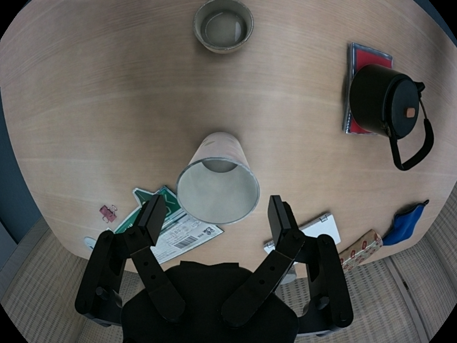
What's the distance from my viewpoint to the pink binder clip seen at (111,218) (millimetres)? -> 293
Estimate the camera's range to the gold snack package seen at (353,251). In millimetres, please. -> 343
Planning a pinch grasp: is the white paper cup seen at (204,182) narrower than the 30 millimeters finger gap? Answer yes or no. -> No
